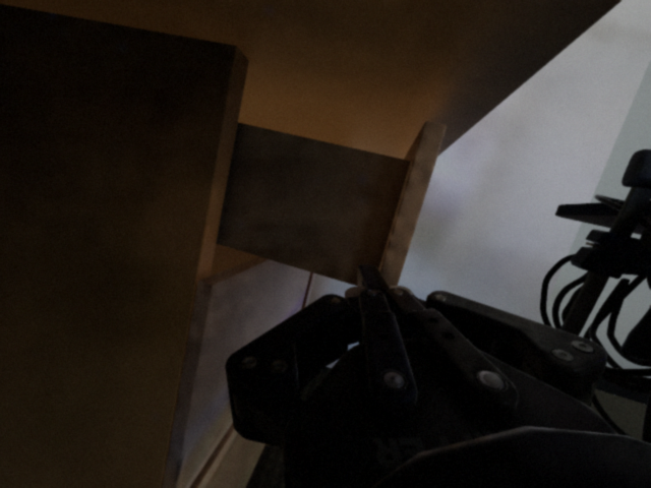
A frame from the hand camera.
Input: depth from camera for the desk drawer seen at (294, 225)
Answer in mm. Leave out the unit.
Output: 201
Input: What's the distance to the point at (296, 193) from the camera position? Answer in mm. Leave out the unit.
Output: 198
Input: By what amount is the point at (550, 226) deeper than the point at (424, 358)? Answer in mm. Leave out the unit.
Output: 752
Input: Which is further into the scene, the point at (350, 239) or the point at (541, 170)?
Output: point at (541, 170)
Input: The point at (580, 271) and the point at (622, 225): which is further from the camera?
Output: point at (580, 271)
